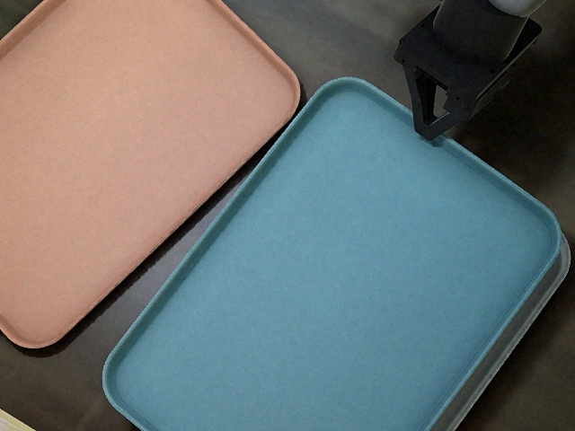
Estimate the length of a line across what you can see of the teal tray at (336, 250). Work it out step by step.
Actual size: about 21.8 cm
Edges: (213, 220), (452, 399)
Size in the image = sqrt((452 - 213)^2 + (399 - 220)^2) = 299 px
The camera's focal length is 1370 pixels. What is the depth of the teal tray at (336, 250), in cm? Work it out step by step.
Distance = focal length * actual size / size in the image = 1370 * 21.8 / 299 = 99.9 cm
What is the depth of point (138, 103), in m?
1.102
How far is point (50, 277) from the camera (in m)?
1.077
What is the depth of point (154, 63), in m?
1.108
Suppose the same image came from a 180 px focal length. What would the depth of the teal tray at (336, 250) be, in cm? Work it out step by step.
Distance = focal length * actual size / size in the image = 180 * 21.8 / 299 = 13.1 cm
